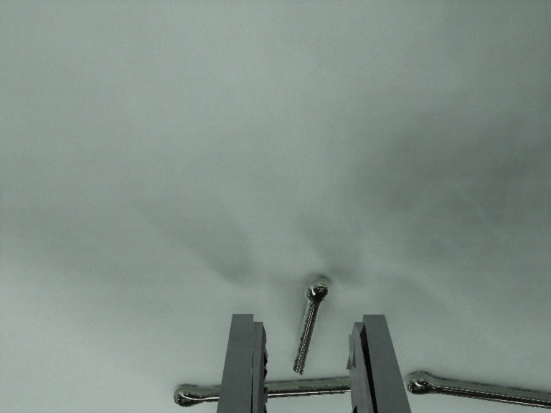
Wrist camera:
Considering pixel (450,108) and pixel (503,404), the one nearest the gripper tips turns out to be pixel (450,108).
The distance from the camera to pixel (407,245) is twelve centimetres.
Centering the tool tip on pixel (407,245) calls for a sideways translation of two centimetres to the right.
